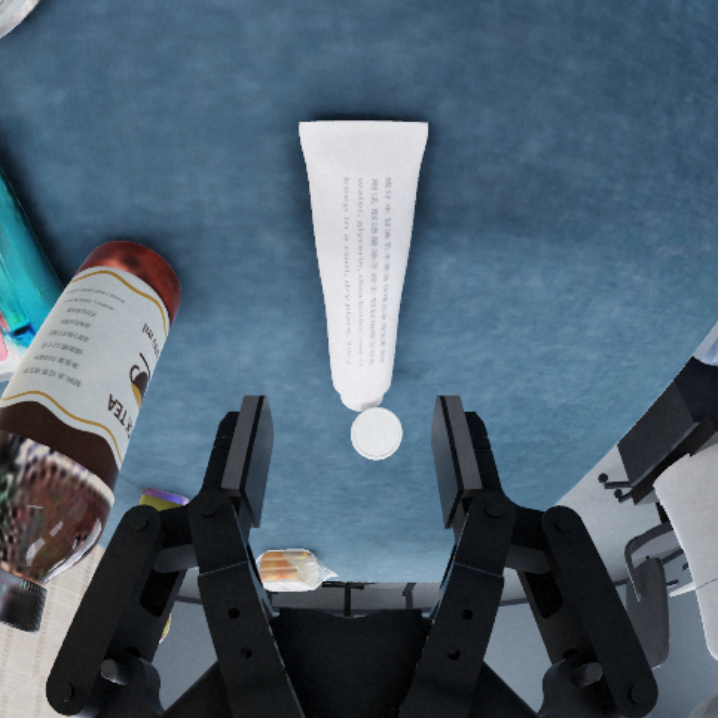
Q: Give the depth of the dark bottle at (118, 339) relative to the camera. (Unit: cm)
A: 17.1 centimetres
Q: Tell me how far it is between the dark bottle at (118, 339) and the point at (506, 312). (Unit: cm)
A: 21.1 centimetres
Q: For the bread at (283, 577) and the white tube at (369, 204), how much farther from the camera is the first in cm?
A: 36.7 centimetres
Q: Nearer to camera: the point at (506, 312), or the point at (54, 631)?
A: the point at (506, 312)
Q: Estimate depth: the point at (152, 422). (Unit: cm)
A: 33.9 centimetres
